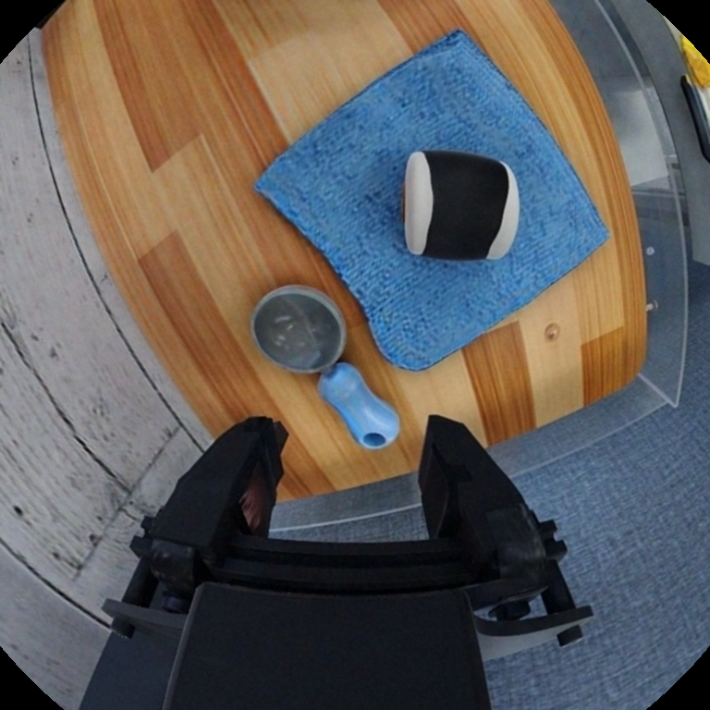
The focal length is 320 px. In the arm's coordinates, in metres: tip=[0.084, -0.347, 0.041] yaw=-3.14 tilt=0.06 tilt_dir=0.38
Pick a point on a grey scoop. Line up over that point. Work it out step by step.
Grey scoop: pixel (286, 337)
Going straight down, the gripper lands at: (354, 396)
Offset right in the image ≈ -0.030 m
Offset up in the image ≈ 0.019 m
Image right, in the arm's axes = (cos(yaw), sin(yaw)) = (cos(-3.14), sin(-3.14)) = (-1.000, -0.002)
Image up, in the arm's axes = (-sin(yaw), cos(yaw)) = (0.002, -1.000)
Move = offset right * image right + offset up * image up = -0.030 * (-1.000, -0.002) + 0.019 * (0.002, -1.000) = (0.030, -0.019) m
New position = tip + move = (0.084, -0.347) + (0.030, -0.019) = (0.114, -0.366) m
Distance to move = sqrt(0.030^2 + (-0.019)^2) = 0.036 m
Lined up already (within 0.02 m)? 0.036 >= 0.02, so no
